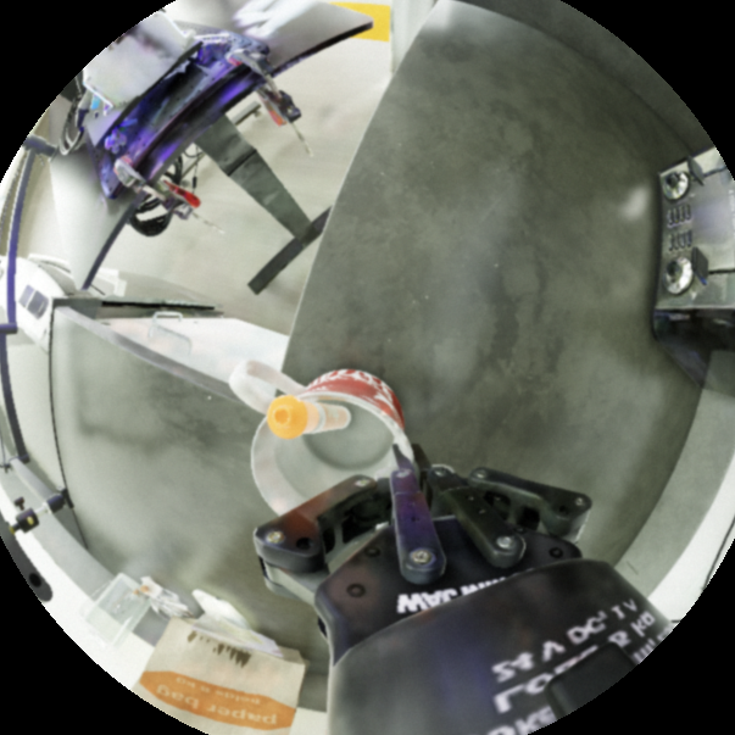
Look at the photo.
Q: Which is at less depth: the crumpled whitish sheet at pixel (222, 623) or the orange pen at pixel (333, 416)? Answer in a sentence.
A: From the camera's viewpoint, the closer of the crumpled whitish sheet at pixel (222, 623) and the orange pen at pixel (333, 416) is the orange pen.
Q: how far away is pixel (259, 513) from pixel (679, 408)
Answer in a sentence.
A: Taking depth into account, pixel (679, 408) and pixel (259, 513) are 60.0 centimeters apart.
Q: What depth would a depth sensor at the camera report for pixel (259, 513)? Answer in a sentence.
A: The distance between the lens and pixel (259, 513) is 27.1 centimeters.
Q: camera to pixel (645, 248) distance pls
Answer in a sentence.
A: The image puts pixel (645, 248) at a depth of 20.3 centimeters.
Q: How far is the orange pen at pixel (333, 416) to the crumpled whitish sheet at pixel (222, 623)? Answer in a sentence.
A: Taking depth into account, the orange pen at pixel (333, 416) and the crumpled whitish sheet at pixel (222, 623) are 49.4 centimeters apart.
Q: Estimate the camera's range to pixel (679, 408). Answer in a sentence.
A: The distance from the camera to pixel (679, 408) is 23.0 centimeters.
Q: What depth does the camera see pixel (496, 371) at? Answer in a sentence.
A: Pixel (496, 371) is at a depth of 23.6 centimeters.
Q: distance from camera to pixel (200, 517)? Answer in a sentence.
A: In this image, the depth of pixel (200, 517) is roughly 27.9 centimeters.
